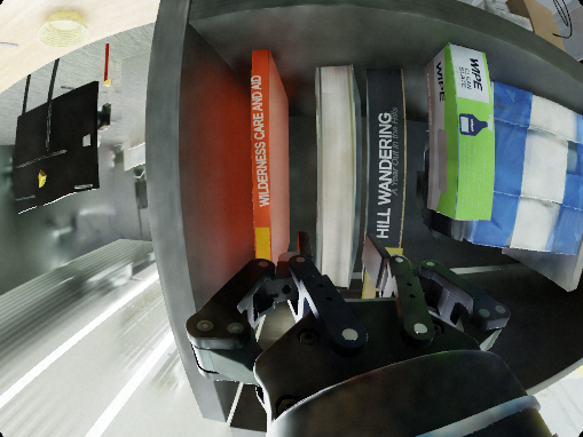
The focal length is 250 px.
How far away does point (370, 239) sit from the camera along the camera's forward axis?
6.17 inches

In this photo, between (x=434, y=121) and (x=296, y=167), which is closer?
(x=434, y=121)

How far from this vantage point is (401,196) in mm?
214

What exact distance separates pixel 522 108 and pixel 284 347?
0.975ft

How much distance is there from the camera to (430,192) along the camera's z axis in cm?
19.1

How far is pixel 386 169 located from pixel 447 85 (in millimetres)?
96

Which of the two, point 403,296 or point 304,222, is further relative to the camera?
point 304,222

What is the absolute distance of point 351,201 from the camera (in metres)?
0.22

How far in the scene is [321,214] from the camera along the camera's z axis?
0.753ft

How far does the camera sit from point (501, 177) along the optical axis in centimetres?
18.1

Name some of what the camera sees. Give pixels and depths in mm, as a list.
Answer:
- thick book (333,251): 233 mm
- orange book (268,216): 190 mm
- dark grey book (394,137): 205 mm

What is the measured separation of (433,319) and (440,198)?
0.395ft

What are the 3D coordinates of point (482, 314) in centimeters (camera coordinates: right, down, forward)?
(7.9, 4.0, 7.6)

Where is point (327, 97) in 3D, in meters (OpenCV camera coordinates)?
(0.032, -0.109, 0.206)

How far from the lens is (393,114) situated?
201mm

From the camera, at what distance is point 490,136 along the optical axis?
131 millimetres

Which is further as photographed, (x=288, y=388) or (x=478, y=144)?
(x=478, y=144)

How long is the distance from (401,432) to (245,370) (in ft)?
0.18
